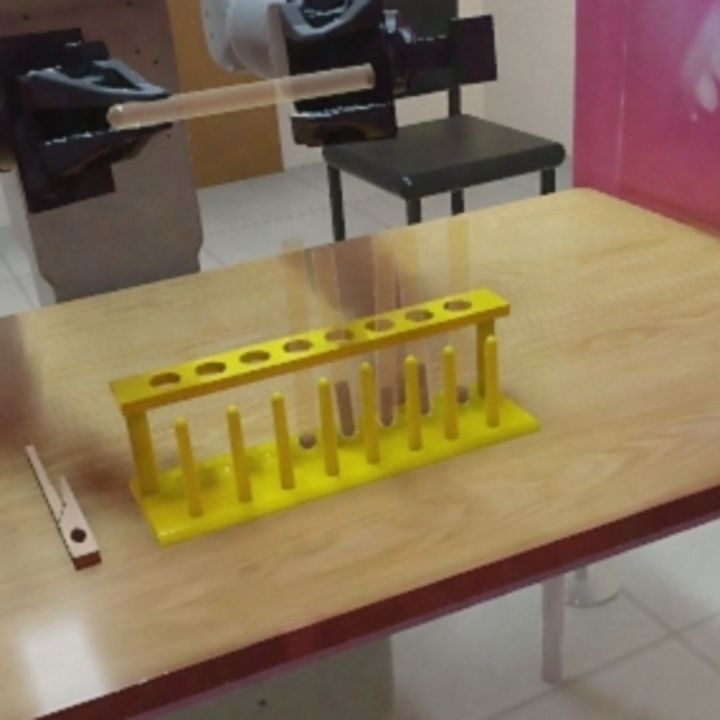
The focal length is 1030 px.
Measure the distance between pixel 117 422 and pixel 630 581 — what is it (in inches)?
46.13

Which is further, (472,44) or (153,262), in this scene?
(153,262)

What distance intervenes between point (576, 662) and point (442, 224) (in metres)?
0.764

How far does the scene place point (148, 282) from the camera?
1150mm

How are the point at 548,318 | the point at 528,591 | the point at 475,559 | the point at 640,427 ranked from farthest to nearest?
the point at 528,591, the point at 548,318, the point at 640,427, the point at 475,559

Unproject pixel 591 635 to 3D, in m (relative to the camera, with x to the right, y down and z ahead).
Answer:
(0.373, 0.443, 1.634)

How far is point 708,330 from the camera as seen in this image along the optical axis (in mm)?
908

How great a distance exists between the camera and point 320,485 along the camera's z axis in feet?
2.342

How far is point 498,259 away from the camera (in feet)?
3.620

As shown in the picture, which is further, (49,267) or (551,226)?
(551,226)

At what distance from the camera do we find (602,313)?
0.959 metres

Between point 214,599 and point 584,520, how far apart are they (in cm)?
24.2

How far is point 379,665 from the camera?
1382mm

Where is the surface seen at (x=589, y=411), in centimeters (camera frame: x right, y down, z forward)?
(17.8, 4.1, 79.3)

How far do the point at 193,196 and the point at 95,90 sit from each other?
0.555m

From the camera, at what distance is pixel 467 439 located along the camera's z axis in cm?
75.4

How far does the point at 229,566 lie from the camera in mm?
650
